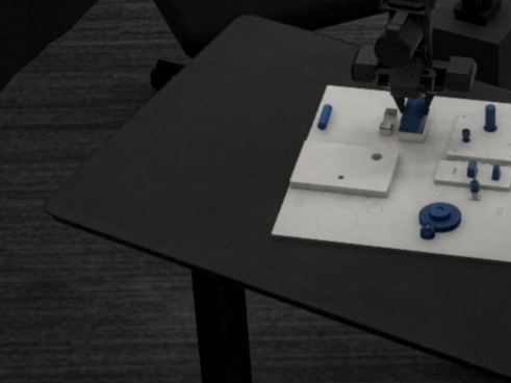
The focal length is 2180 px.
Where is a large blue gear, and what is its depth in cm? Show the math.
Position in the image: (448, 214)
Edge pixels: (419, 217), (461, 217)
Size in pixels = 461 - 419 = 42 px
Actual size ≈ 6.1 cm
Depth = focal length * actual size / size in pixels = 2180 * 6.1 / 42 = 316.6 cm
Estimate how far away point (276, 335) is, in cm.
417.3
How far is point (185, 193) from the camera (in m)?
3.337
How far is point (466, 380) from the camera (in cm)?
405.6
